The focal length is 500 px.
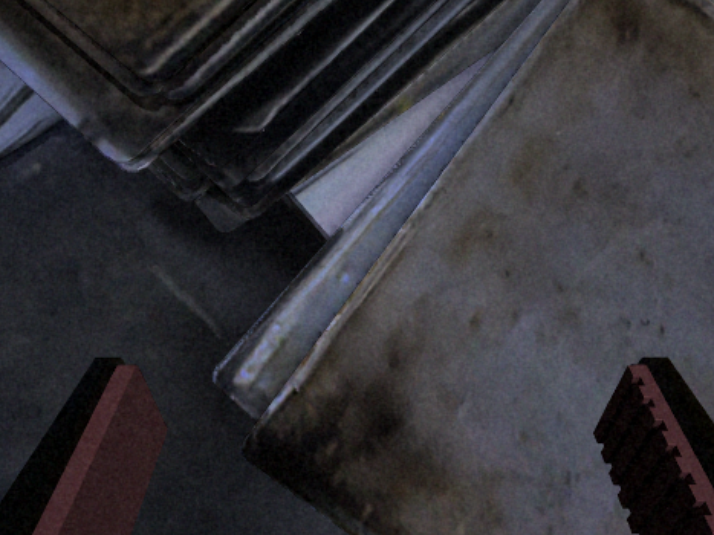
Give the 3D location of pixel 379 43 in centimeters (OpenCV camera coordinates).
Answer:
(1.5, -14.1, 32.1)

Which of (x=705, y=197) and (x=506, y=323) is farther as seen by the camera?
(x=705, y=197)

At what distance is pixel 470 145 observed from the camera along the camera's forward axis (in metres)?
0.317

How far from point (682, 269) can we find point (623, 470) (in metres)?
0.289

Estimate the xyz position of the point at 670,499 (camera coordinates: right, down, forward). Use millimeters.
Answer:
(45, 33, 68)

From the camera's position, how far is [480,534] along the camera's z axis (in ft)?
0.891

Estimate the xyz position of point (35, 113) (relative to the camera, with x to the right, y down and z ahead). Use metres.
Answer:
(-0.679, -0.323, 1.090)

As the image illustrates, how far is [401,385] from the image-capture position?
0.938ft

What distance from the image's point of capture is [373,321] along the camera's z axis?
0.293 metres

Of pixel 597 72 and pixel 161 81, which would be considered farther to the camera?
pixel 597 72

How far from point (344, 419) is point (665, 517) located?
22.4 centimetres

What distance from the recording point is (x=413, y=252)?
30.4 cm

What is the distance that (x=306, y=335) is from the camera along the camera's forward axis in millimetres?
295

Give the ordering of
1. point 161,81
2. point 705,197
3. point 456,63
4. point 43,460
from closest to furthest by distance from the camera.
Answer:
point 43,460
point 161,81
point 705,197
point 456,63

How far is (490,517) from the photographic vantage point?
274 millimetres

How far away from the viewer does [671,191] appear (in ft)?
1.067

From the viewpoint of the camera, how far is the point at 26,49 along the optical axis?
22.1 centimetres

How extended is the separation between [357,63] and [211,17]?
0.129 meters

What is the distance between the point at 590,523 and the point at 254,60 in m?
0.306

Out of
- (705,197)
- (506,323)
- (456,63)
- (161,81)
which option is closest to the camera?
(161,81)

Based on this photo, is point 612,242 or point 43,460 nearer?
point 43,460

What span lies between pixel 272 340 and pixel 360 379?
5.6cm

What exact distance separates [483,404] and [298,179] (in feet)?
0.649
